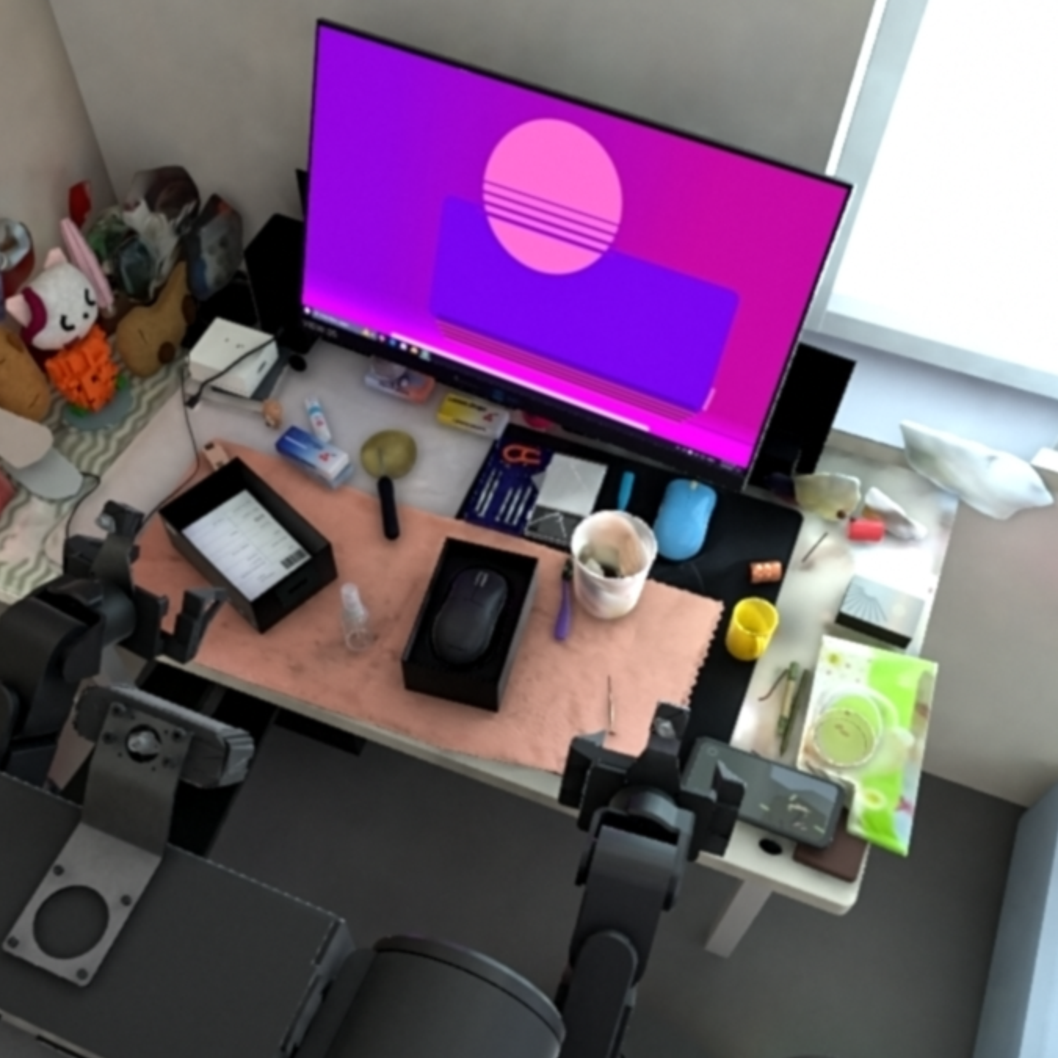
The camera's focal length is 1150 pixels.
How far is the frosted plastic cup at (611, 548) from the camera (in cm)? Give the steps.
Real size ≈ 12.3 cm
Opposite edges: (586, 611), (626, 513)
Apparent size = √((626 - 586)² + (611 - 513)²) = 106 px
Distance = focal length · real size / apparent size = 1150 · 12.3 / 106 = 133.4 cm
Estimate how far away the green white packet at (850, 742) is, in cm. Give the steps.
Real size ≈ 12.7 cm
Opposite edges: (802, 733), (923, 757)
Apparent size = √((923 - 802)² + (757 - 733)²) = 123 px
Distance = focal length · real size / apparent size = 1150 · 12.7 / 123 = 118.7 cm
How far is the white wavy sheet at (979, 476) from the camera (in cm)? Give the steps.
Real size ≈ 18.1 cm
Opposite edges: (904, 444), (1044, 504)
Apparent size = √((1044 - 904)² + (504 - 444)²) = 152 px
Distance = focal length · real size / apparent size = 1150 · 18.1 / 152 = 136.9 cm
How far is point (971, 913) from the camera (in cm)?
191.2
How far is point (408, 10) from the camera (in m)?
1.193
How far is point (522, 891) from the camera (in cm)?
193.3
